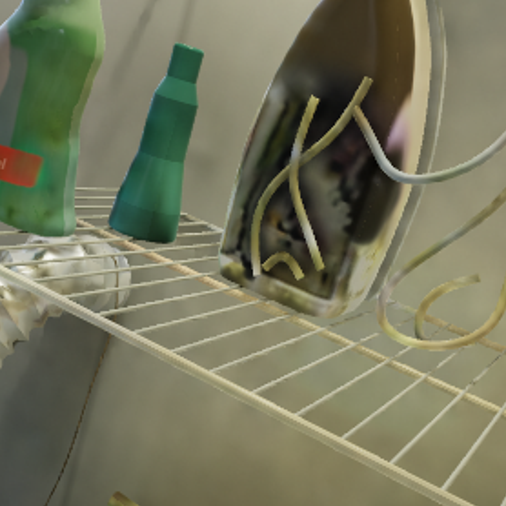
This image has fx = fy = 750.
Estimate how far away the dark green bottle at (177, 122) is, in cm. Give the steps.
Physical span ≈ 15.2 cm
Endpoints: (138, 240), (202, 49)
Apparent span = √((202 - 138)² + (240 - 49)²) = 201 px
Depth = focal length · physical span / apparent span = 750 · 15.2 / 201 = 56.7 cm
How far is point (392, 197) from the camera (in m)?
0.51
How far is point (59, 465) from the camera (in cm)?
90.1
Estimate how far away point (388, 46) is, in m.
0.48
